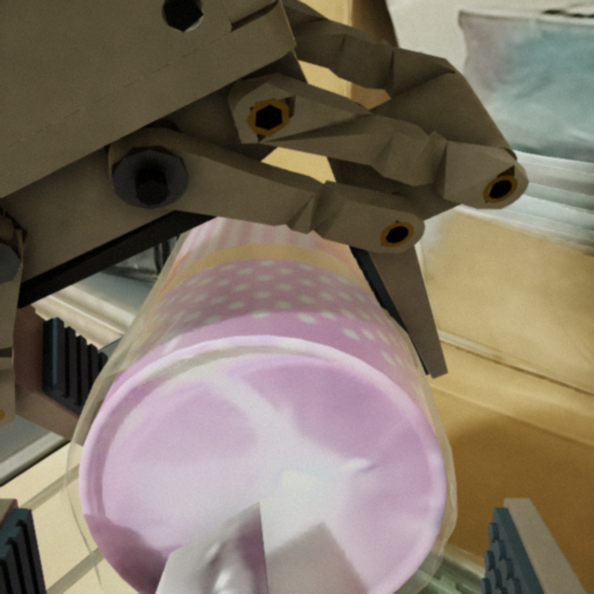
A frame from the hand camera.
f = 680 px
Need depth of the spot at pixel 173,44 from the camera. -> Close to 3.0 in.
What's the camera's distance to the spot at pixel 474,424? -> 17.4 in or so.
Where along the depth axis is the spot at pixel 463,79, counting from the camera? -> The spot at pixel 463,79 sits about 4.9 in away.
Is the spot at pixel 282,363 more in the foreground than the spot at pixel 562,300? (yes/no) -> yes
Work out whether the spot at pixel 487,100 or the spot at pixel 423,68 is the more distant one. -> The spot at pixel 487,100 sits farther back.
Between the spot at pixel 487,100 and the spot at pixel 173,44, what's the distance? -> ~14.7 in
